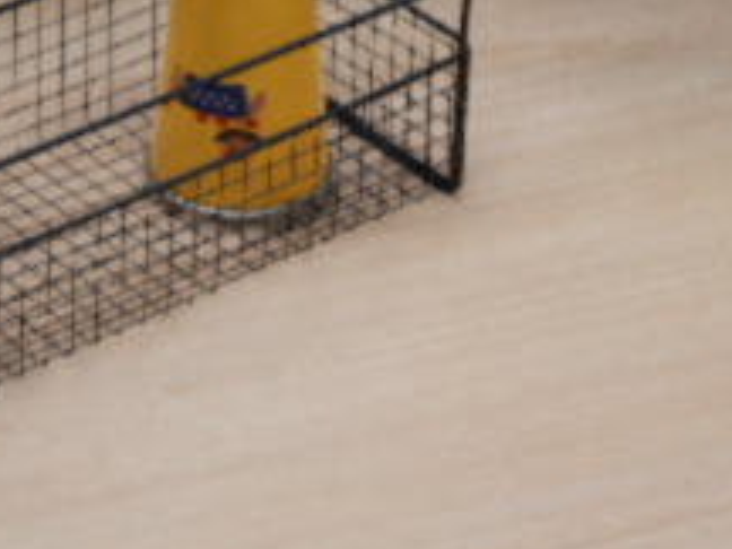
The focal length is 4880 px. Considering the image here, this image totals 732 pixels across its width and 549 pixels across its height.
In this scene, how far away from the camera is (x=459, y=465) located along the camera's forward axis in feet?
6.564

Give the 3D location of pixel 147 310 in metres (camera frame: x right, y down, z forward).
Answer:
(-0.093, 0.015, 2.083)

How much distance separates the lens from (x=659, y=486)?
6.544 feet

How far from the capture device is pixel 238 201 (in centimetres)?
213.1

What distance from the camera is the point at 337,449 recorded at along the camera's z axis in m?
2.007

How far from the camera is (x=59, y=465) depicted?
6.528 ft

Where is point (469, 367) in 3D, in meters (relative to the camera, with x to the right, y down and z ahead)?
(0.043, 0.039, 2.058)

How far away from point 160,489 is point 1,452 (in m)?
0.069

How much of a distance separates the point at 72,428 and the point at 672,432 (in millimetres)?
248

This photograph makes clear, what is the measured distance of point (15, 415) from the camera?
2.017m

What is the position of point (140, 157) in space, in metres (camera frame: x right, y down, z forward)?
(-0.101, -0.052, 2.181)

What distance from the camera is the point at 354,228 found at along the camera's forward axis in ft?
6.987

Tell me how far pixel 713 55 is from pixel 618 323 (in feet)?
0.736

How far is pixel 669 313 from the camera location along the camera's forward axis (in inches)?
82.52

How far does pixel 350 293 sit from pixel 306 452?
0.117 metres

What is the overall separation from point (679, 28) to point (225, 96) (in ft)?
0.911

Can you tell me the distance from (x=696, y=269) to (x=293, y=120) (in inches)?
7.33

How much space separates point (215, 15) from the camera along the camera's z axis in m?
2.089
